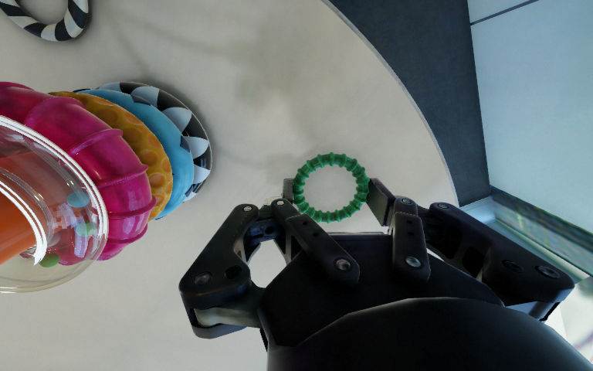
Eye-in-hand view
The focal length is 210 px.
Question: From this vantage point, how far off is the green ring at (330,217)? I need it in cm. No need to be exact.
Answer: About 17 cm.

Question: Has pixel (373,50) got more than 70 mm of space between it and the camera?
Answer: Yes

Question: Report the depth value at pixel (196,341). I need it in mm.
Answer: 310 mm, roughly.

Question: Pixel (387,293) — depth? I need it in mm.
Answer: It's about 70 mm away.

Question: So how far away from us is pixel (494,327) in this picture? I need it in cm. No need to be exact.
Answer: The camera is 4 cm from pixel (494,327).

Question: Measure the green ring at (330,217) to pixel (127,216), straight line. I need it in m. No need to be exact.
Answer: Around 0.13 m, point to point.

